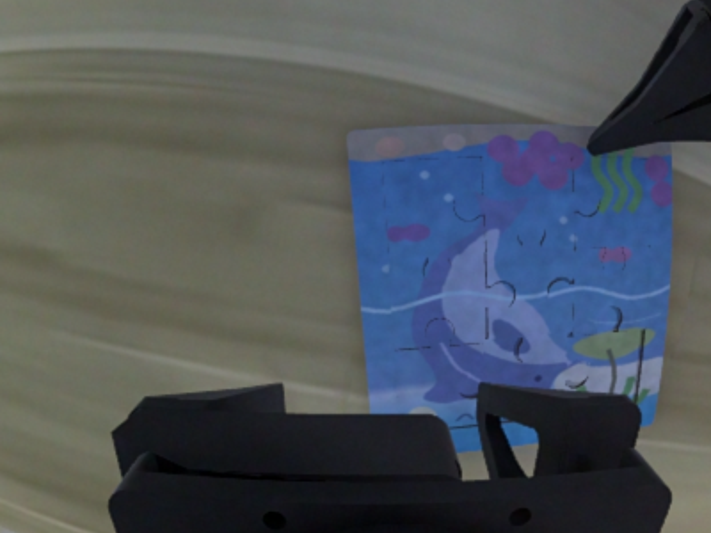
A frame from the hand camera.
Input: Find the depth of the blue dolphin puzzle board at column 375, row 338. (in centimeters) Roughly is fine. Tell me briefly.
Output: Estimated at 20 cm.
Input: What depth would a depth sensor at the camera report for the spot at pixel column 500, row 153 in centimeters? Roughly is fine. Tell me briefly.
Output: 19 cm.
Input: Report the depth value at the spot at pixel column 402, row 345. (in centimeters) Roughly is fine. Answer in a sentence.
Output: The camera is 20 cm from the spot at pixel column 402, row 345.
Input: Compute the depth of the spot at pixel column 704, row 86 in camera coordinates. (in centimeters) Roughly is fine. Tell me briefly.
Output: Estimated at 12 cm.
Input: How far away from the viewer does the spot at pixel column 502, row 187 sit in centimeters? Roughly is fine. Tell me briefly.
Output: 19 cm, roughly.
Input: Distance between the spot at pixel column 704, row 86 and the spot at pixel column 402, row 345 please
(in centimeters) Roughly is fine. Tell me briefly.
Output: Best guess: 15 cm.
